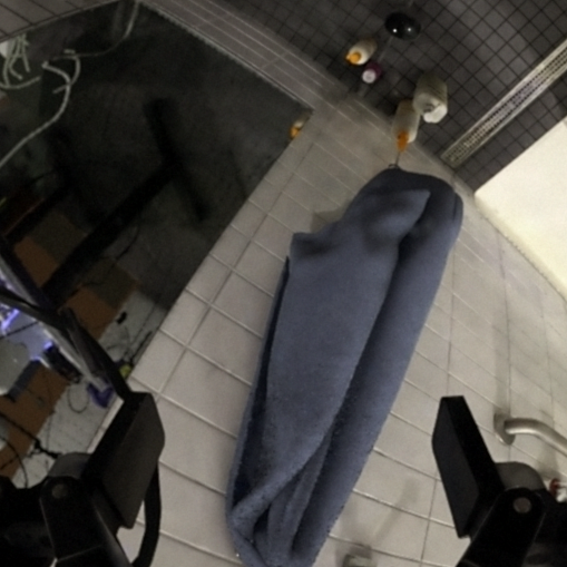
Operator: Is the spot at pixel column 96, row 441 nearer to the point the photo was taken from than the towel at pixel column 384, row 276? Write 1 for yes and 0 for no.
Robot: 1
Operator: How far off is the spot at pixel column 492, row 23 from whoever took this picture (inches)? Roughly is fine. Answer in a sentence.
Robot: From the lens, the spot at pixel column 492, row 23 is about 33 inches away.
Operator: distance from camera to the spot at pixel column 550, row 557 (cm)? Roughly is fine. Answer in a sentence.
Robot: The camera is separated from the spot at pixel column 550, row 557 by 6 centimetres.
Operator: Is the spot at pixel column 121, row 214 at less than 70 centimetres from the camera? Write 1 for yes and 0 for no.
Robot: 1
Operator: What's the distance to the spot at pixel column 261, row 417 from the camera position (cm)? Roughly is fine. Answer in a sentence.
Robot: The estimated depth of the spot at pixel column 261, row 417 from the camera is 48 centimetres.
